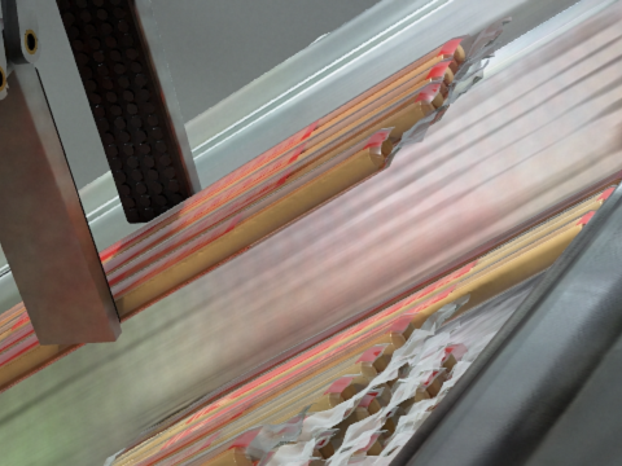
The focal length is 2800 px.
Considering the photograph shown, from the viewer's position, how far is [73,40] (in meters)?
0.72

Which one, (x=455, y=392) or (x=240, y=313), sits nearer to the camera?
(x=455, y=392)

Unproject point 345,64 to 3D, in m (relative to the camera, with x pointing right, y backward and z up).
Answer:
(0.010, -0.817, 0.049)

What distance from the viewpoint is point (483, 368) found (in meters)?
0.56

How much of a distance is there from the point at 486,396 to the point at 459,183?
0.750 feet

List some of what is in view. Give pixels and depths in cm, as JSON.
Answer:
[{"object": "chopstick packet", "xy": [319, 193], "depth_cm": 65.6}]

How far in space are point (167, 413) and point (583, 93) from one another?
0.577 feet

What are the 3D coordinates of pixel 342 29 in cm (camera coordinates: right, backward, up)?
(1.0, -84.6, 6.2)

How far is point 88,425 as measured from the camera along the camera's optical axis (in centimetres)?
84.7

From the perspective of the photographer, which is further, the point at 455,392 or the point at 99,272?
the point at 99,272

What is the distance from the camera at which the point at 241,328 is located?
31.85 inches

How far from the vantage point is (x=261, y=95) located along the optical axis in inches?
34.15

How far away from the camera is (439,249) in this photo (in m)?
0.77

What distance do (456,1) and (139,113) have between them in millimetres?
95

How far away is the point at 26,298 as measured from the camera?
27.26 inches

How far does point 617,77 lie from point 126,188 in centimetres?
13.2

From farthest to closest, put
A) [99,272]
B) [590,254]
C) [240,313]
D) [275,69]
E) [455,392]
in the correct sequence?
[275,69]
[240,313]
[99,272]
[590,254]
[455,392]

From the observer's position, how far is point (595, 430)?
503 millimetres
